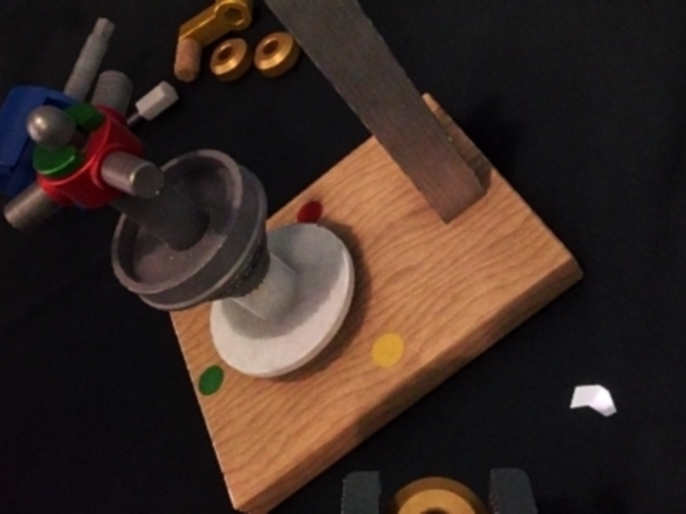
Should the gripper go up or down in the onboard camera view so it's aimed squarely at the roller at 273,60?
Answer:
up
left/right distance from the fingertips to the spider at 119,164
In cm, please. Roughly is fine. Use signs: + is left.
Answer:
8
How far away along the pointing direction is the boot at 205,273 from the gripper fingertips (cm)? Roughly is fine.
Answer:
7
Which is nearer to the fingertips of the gripper, the crank at 187,39 or the stand at 402,263?
Answer:
stand
I'm teleoperating. How do I nudge the gripper in its own frame to get to the circlip at 52,166 (cm)? Roughly is fine. Positive means left and up and forward.
Answer:
(10, 6, 6)
How far left or right should I steer the arm to line up with the roller at 273,60 (cm)? Roughly is fine. Count left as positive.
Answer:
7
What depth would a depth sensor at the camera report for the spider at 119,164 (cm)? Roughly is fine.
Answer:
20
what sideways move puts the gripper in line with the boot at 205,273 (cm)? Roughly is fine. Positive means left.
Answer:
7
